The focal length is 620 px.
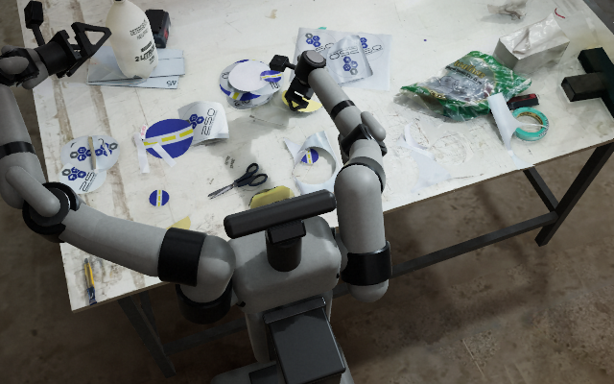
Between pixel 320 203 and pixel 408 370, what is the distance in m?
1.54

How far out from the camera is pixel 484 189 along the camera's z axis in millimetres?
2754

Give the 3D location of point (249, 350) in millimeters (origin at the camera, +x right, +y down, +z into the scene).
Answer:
(-216, 601, 2353)

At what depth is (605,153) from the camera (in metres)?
2.04

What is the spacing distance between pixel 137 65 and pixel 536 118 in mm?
1131

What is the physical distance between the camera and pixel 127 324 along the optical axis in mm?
2402

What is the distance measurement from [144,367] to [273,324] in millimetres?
1364

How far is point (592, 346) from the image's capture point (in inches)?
93.58

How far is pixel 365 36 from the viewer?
1.93m

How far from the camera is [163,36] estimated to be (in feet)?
6.10

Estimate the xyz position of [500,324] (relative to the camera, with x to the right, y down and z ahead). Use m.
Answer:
(0.752, 0.517, 2.418)

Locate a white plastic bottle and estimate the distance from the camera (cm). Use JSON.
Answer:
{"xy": [134, 42], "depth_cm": 167.3}

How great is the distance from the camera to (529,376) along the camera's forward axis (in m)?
2.31

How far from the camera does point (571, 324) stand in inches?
95.41

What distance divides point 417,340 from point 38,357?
1.43 meters

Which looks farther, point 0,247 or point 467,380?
point 0,247

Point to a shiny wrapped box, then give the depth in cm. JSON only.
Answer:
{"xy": [518, 58], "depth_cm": 177.8}

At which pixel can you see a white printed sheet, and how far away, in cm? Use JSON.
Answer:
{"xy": [206, 119], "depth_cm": 171.4}

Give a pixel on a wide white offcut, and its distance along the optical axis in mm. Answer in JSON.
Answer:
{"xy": [430, 177], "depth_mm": 1640}

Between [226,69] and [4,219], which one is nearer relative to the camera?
[226,69]

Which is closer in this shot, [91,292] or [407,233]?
[91,292]
